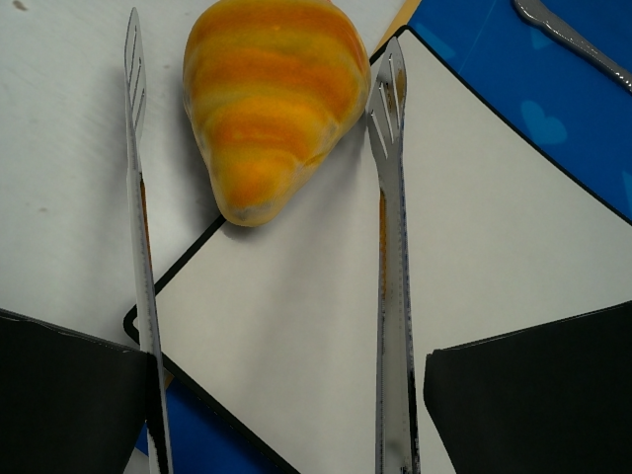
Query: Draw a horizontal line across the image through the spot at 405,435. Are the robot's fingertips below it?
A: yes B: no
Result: B: no
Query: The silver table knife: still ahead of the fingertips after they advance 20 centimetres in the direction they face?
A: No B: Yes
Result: B: Yes
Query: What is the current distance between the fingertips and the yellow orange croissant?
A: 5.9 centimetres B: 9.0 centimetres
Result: B: 9.0 centimetres
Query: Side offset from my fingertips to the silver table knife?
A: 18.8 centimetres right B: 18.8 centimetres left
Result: A: 18.8 centimetres right
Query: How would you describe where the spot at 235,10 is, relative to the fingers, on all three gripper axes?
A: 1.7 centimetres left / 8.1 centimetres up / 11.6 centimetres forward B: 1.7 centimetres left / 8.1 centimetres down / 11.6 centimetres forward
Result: A: 1.7 centimetres left / 8.1 centimetres up / 11.6 centimetres forward
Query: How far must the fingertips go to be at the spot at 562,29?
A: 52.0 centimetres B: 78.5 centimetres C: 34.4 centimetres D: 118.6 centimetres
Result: C: 34.4 centimetres
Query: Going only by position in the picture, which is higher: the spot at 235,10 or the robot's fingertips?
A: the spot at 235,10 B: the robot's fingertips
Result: A: the spot at 235,10
